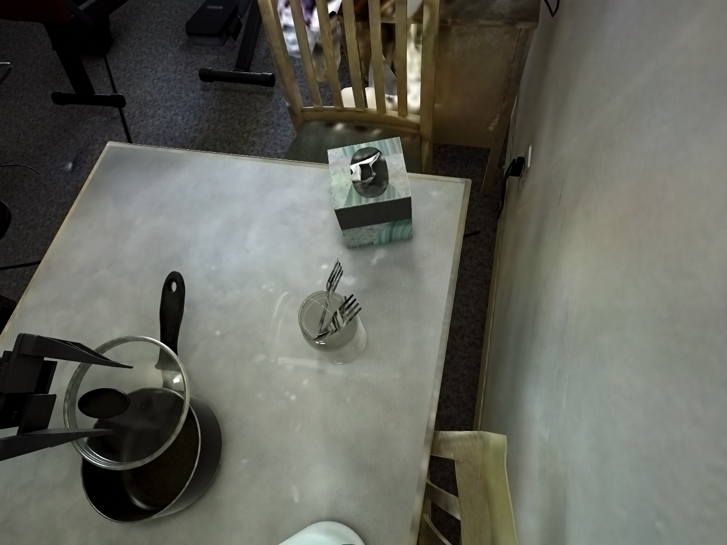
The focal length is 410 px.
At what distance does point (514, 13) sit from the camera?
0.953 m

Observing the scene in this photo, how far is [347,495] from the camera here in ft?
1.837

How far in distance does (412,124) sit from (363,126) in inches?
5.57

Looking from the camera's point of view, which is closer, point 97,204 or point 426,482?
point 426,482

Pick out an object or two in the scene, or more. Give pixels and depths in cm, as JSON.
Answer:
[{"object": "silver fork", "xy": [328, 298], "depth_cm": 53.0}, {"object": "wooden chair", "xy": [314, 122], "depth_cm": 122.0}]

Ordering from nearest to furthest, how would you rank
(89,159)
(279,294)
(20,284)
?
1. (279,294)
2. (20,284)
3. (89,159)

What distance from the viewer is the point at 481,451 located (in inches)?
17.24

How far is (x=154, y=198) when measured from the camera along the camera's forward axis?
0.803 metres

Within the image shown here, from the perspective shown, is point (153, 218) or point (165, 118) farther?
point (165, 118)

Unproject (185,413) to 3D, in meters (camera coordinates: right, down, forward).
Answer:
(-0.232, 0.184, 0.539)

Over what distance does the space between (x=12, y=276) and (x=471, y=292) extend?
1.838m

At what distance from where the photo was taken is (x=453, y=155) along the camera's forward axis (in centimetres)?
166.8

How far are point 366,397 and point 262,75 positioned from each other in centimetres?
176.2

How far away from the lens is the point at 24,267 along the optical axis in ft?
5.617

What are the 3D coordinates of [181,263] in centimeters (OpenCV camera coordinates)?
(-32.5, -1.6, 73.7)

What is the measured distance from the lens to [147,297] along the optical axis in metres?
0.719

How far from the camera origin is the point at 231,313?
0.687 metres

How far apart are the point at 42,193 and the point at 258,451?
1908 mm
